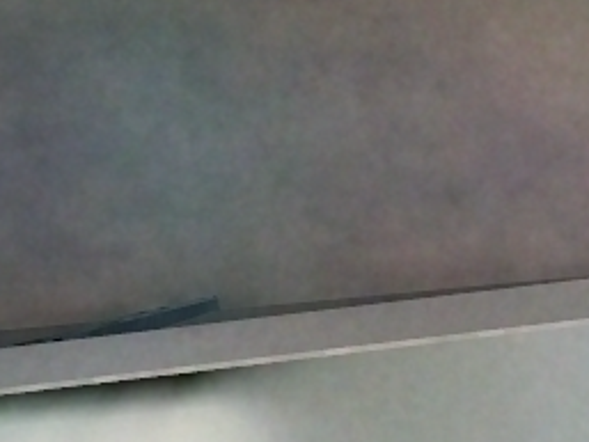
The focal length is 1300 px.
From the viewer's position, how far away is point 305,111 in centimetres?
75.3

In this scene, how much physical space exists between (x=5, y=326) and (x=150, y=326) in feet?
0.948

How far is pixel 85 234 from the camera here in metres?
0.756

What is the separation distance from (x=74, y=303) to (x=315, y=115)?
0.578 ft

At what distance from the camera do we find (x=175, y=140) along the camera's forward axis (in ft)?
2.480

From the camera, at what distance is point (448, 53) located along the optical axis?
751 millimetres

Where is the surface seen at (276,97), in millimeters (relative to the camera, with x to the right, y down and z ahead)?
(-10, -71, 754)

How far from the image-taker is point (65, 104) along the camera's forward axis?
75.9 centimetres

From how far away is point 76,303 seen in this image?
2.477 ft

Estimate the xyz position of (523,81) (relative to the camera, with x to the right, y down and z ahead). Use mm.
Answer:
(132, -80, 749)

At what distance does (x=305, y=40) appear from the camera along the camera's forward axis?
755 millimetres

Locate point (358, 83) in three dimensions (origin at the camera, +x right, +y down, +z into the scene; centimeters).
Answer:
(3.7, -7.9, 75.2)

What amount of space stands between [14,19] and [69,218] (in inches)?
4.67

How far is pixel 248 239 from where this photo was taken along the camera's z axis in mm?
752

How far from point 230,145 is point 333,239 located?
8.0 cm

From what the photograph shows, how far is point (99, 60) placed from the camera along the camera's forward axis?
75.9 centimetres

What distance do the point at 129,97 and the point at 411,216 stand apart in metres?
0.176

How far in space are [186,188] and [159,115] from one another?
0.148ft
